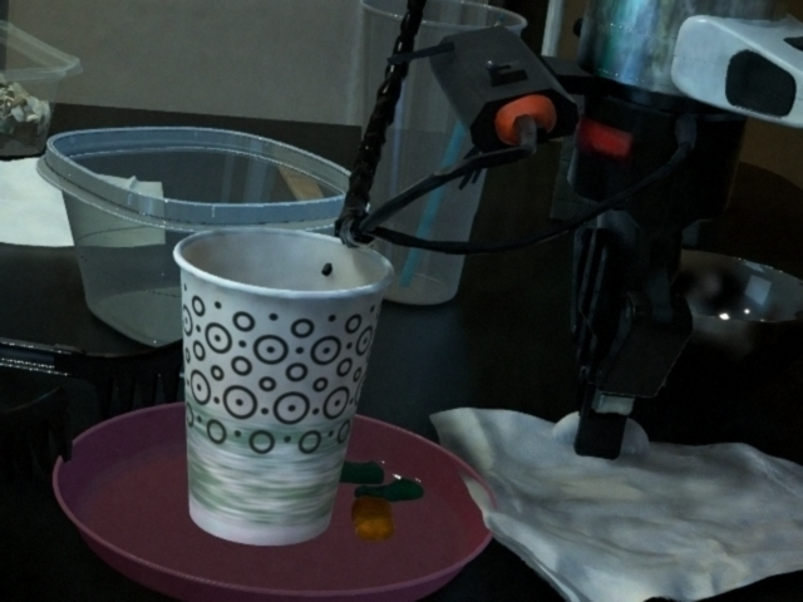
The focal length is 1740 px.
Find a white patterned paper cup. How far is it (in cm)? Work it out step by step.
Pixel: (245, 359)
Edges: (284, 229), (284, 545)
Apparent size = 545 - 229 = 316 px
Actual size ~ 13.4 cm
Depth = focal length * actual size / apparent size = 1740 * 13.4 / 316 = 73.8 cm
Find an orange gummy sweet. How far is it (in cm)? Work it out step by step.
Pixel: (374, 516)
Edges: (351, 517), (392, 517)
Apparent size = 392 - 351 = 41 px
Actual size ~ 1.8 cm
Depth = focal length * actual size / apparent size = 1740 * 1.8 / 41 = 76.4 cm
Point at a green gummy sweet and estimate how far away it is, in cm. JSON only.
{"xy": [394, 491], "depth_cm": 76.5}
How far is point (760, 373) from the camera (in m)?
0.913
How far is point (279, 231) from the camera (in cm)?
73.8
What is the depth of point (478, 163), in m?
0.620
